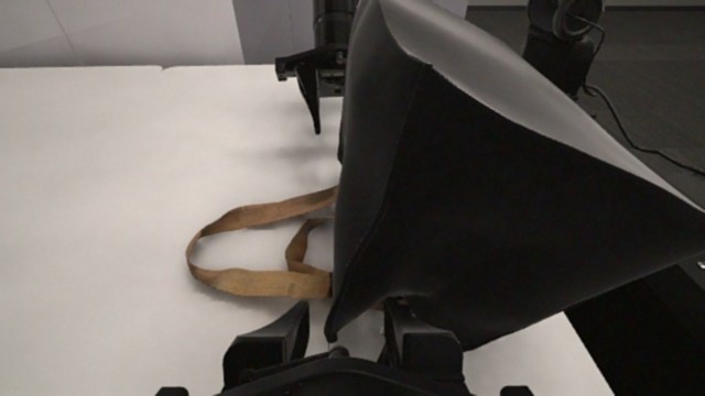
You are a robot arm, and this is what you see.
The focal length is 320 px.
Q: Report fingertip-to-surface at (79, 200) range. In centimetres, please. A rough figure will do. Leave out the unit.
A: 38
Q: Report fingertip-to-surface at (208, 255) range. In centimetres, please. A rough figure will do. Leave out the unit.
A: 19
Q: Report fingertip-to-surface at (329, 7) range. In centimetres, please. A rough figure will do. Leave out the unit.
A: 35
